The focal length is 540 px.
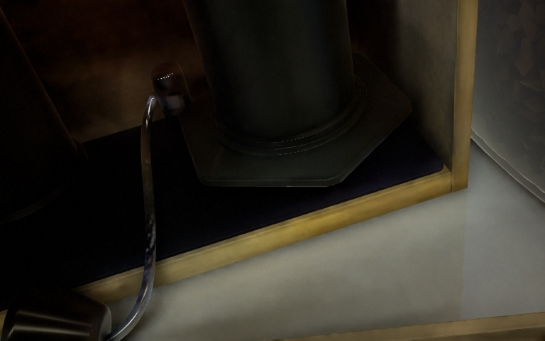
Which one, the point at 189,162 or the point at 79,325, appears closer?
the point at 79,325

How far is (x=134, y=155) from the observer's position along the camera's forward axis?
0.940 feet

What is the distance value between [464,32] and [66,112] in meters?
0.207

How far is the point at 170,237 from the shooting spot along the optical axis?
23.5 centimetres

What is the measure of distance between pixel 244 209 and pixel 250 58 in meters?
0.071

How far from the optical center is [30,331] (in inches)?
7.42

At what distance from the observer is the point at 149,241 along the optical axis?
0.227m

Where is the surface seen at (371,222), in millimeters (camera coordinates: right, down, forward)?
(44, 23, 241)

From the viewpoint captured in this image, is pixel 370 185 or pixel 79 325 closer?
pixel 79 325

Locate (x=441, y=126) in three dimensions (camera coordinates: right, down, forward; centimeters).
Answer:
(7.2, -1.9, 23.1)

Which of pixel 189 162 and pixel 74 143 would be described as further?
pixel 189 162

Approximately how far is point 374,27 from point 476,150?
8.0 centimetres

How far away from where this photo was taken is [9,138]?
209 mm

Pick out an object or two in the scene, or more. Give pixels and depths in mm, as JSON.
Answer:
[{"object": "black coffee press", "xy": [292, 123], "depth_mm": 219}]

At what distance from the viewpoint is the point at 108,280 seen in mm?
226

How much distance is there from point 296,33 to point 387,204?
0.088 meters

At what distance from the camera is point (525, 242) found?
0.217 meters

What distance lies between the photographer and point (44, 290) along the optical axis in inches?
7.84
